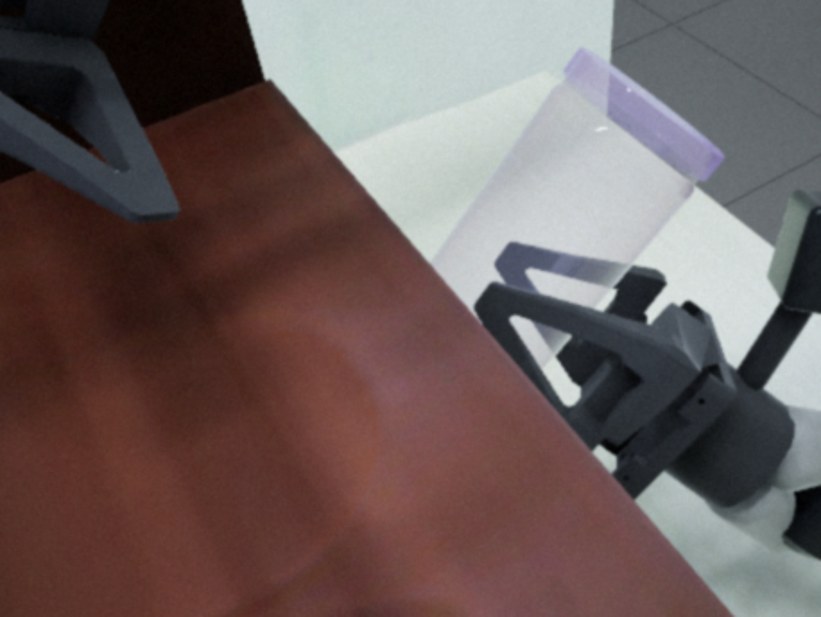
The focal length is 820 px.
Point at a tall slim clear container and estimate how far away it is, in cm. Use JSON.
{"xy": [542, 219], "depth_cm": 32.0}
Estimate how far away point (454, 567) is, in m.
0.229
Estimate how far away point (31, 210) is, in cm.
33.6
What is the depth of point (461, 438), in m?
0.254
